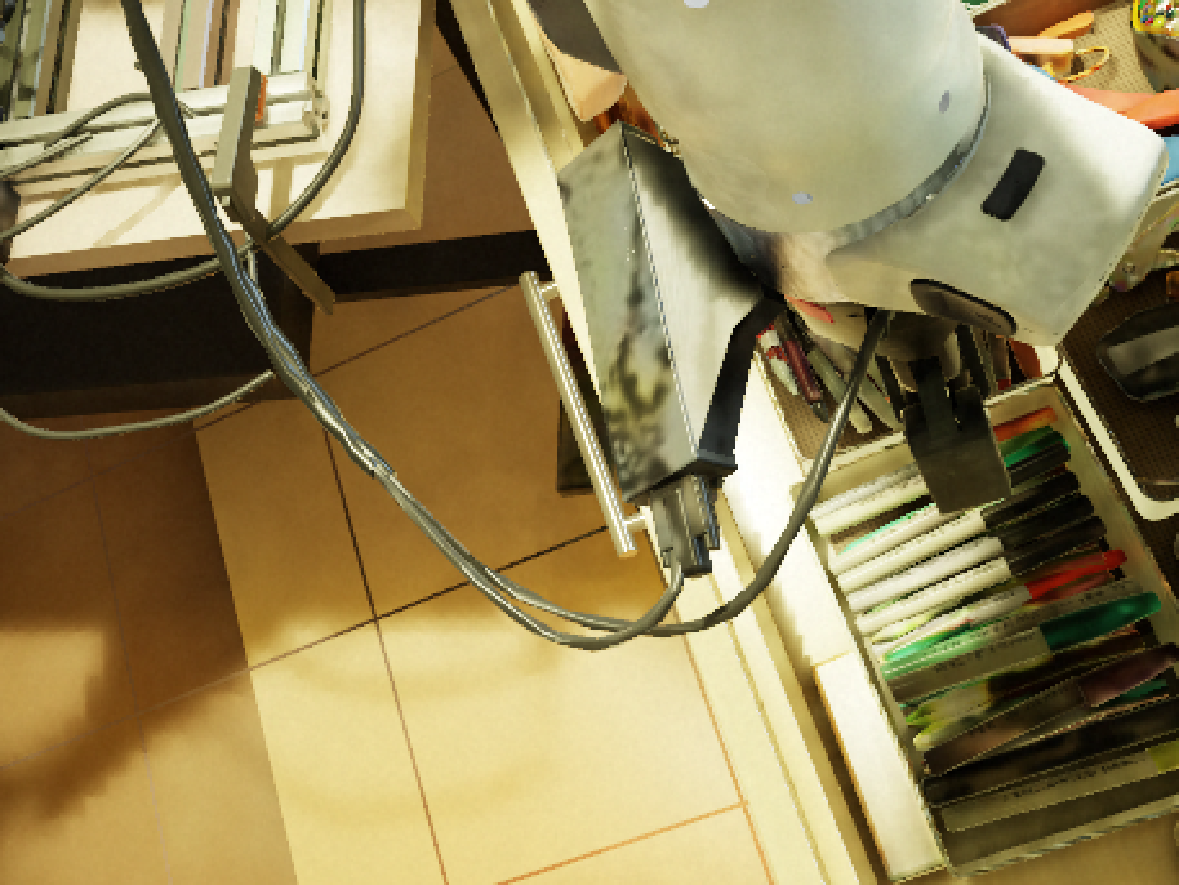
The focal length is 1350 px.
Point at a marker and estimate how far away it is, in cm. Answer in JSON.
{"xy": [886, 594], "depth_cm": 73.8}
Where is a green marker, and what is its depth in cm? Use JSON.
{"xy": [1038, 638], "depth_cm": 69.3}
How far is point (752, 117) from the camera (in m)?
0.336
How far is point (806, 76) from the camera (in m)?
0.322
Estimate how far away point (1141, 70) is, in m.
0.797
